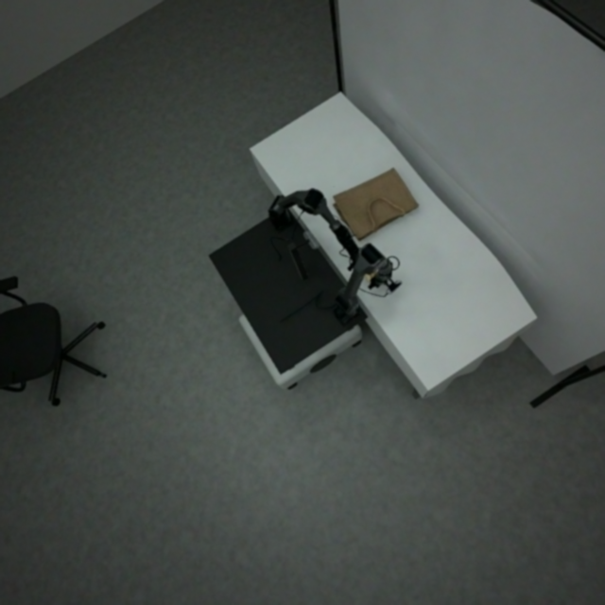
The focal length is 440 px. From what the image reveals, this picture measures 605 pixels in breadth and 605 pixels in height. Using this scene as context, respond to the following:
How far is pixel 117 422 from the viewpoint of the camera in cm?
295.6

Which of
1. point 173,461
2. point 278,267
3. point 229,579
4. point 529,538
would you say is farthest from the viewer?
point 173,461

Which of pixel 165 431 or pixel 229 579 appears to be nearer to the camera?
pixel 229 579

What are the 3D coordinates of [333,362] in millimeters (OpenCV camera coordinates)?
(198, 386, 2856)

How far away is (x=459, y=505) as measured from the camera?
2476 millimetres

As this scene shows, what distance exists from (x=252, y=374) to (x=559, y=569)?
1988 millimetres

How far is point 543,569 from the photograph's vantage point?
2.319m

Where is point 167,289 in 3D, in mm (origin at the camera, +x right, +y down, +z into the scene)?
(-979, -93, 3226)

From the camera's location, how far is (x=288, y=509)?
2611mm

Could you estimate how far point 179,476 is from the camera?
2.773 meters

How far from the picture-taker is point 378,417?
106.31 inches

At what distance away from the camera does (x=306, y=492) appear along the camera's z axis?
262.6 cm

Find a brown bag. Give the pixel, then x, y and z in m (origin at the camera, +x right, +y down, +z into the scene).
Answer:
(375, 207), at (0.376, -0.487, 2.278)

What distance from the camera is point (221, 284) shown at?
317.1 centimetres

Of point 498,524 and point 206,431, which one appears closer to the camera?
point 498,524

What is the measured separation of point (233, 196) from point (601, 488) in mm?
2982

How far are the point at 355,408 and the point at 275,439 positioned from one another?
0.532 metres

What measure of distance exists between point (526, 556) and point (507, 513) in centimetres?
21.3
